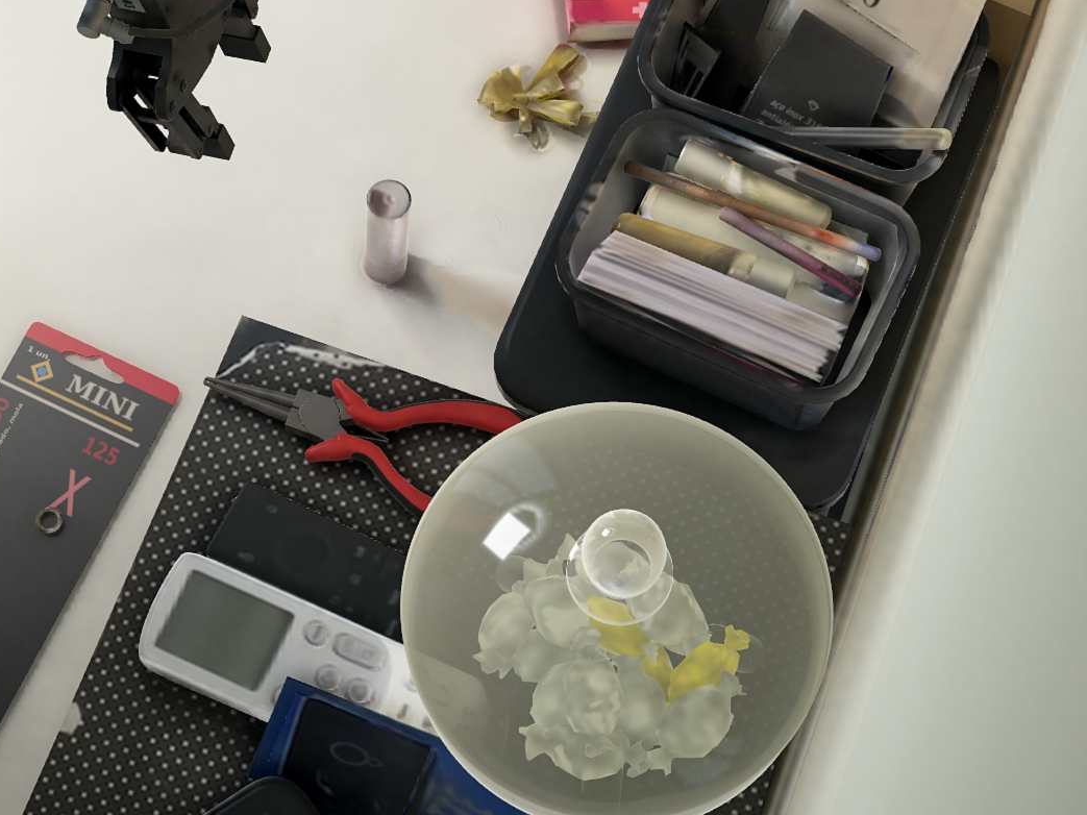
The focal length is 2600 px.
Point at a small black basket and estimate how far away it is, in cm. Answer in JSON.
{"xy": [731, 378], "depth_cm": 101.1}
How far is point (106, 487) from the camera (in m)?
1.128
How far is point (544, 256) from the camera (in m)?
1.069
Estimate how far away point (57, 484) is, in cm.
112.9
